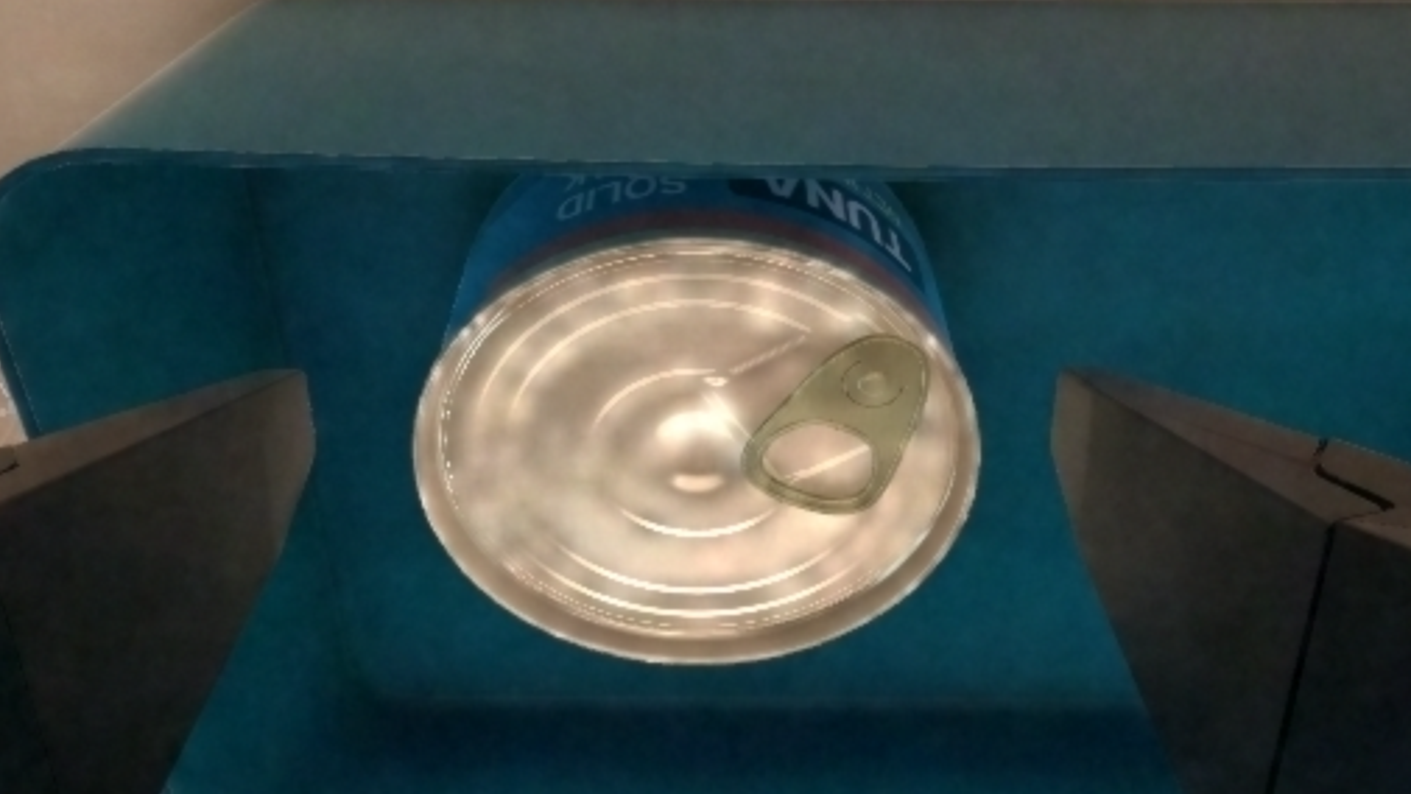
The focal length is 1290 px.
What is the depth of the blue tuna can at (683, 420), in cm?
19.5
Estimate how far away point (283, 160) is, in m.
0.14
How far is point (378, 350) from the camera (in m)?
0.24
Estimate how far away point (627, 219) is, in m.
0.18
